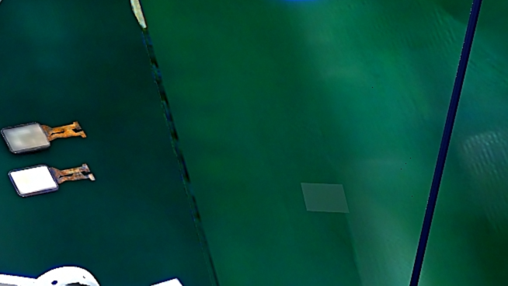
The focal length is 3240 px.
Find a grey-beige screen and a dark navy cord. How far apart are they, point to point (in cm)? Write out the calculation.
Grey-beige screen: pixel (40, 134), depth ~ 291.3 cm
Dark navy cord: pixel (424, 242), depth ~ 245.7 cm
Gap across the image ~ 30.8 cm
Depth gap = 291.3 - 245.7 = 45.6 cm
Total distance = sqrt(gap across the image**2 + depth gap**2) = sqrt(30.8**2 + 45.6**2) = 55.0 cm
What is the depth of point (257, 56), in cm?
303.8
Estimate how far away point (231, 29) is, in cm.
306.5
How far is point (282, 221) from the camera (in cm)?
286.5
